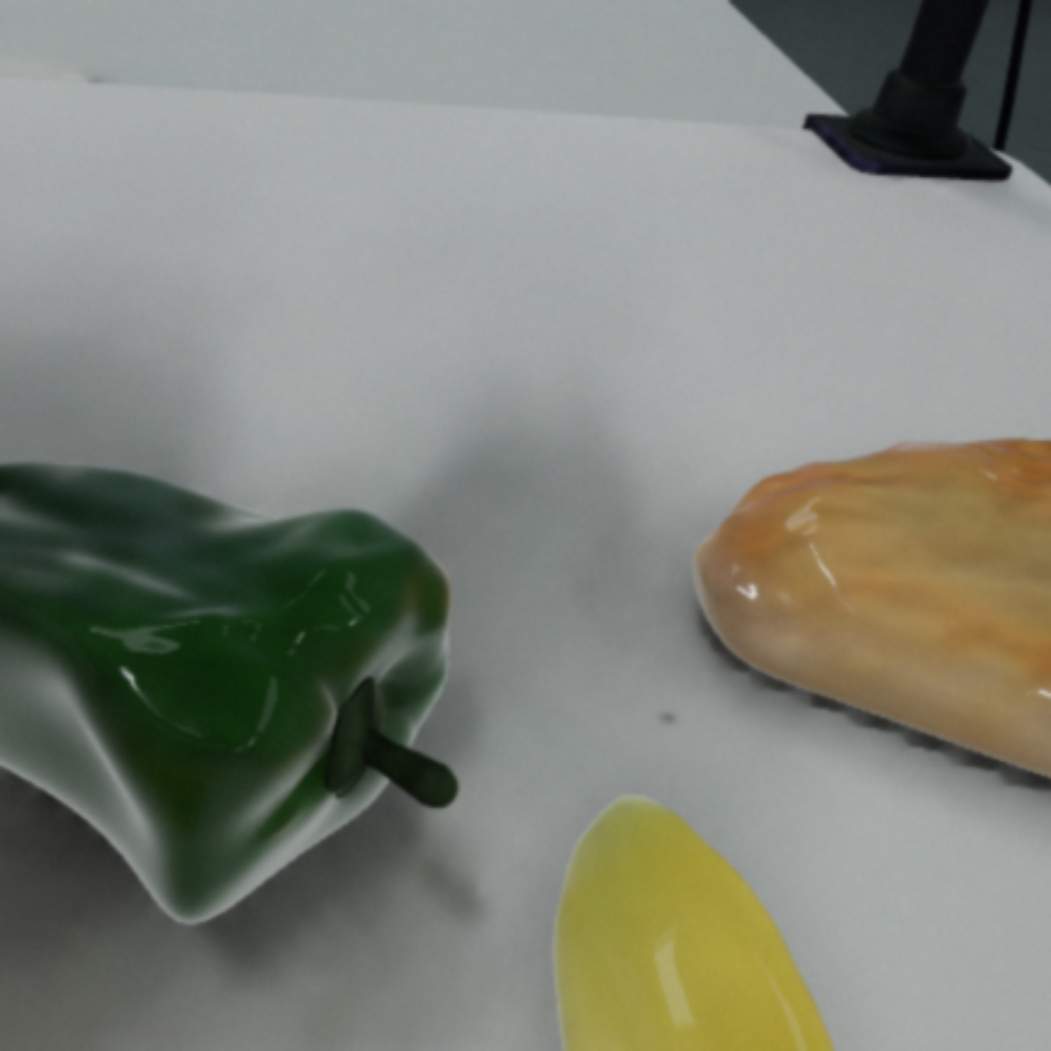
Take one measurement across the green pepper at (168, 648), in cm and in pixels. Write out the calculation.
True size: about 5.4 cm
Edge pixels: (47, 793), (280, 516)
Apparent size = sqrt((280 - 47)^2 + (793 - 516)^2) = 362 px
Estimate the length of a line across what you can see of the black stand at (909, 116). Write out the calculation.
True size: about 4.2 cm
Edge pixels: (906, 177), (912, 80)
Apparent size = sqrt((912 - 906)^2 + (177 - 80)^2) = 97 px
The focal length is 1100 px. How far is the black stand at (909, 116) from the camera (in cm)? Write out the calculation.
Depth = focal length * true size / apparent size = 1100 * 4.2 / 97 = 47.6 cm
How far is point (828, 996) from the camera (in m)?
0.177
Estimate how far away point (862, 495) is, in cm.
22.9
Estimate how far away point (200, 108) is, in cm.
47.6
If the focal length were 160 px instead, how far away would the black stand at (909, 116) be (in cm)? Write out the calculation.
Depth = focal length * true size / apparent size = 160 * 4.2 / 97 = 6.9 cm
